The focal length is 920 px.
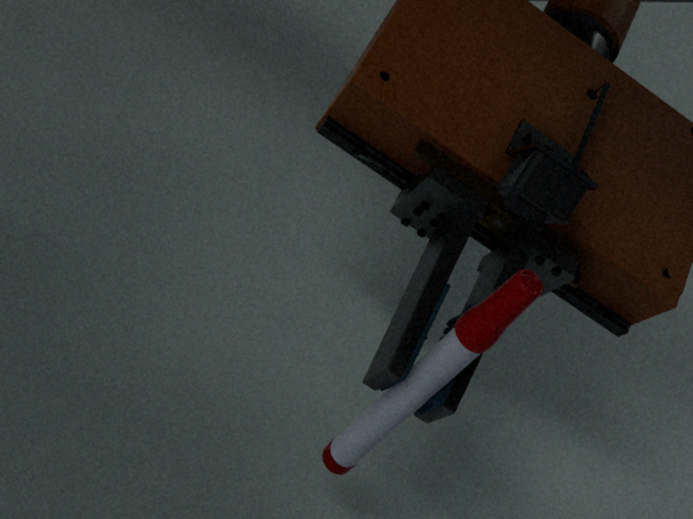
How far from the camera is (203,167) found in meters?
0.495

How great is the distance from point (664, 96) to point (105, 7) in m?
0.566

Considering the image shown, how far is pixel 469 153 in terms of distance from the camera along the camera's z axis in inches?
13.69

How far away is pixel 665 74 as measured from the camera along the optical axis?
0.913 meters

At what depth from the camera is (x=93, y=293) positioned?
0.413 metres

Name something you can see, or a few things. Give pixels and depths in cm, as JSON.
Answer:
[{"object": "red marker cap", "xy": [484, 315], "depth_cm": 29.4}, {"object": "white marker", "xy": [442, 357], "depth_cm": 31.0}]

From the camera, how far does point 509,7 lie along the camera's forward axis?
0.379 metres

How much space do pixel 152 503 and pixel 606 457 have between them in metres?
0.270

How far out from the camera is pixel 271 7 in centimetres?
61.9

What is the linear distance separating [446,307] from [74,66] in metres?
0.241

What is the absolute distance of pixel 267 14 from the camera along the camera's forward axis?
0.611m

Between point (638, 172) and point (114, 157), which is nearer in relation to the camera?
point (638, 172)

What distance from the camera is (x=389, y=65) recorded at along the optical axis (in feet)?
1.139

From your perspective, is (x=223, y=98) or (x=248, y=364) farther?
(x=223, y=98)

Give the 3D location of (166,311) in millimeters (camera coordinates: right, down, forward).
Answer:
(-82, 23, 427)

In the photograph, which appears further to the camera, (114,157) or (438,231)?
(114,157)

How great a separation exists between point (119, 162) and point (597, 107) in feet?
0.781

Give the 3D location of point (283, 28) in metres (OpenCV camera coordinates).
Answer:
(-0.042, -0.154, 0.611)
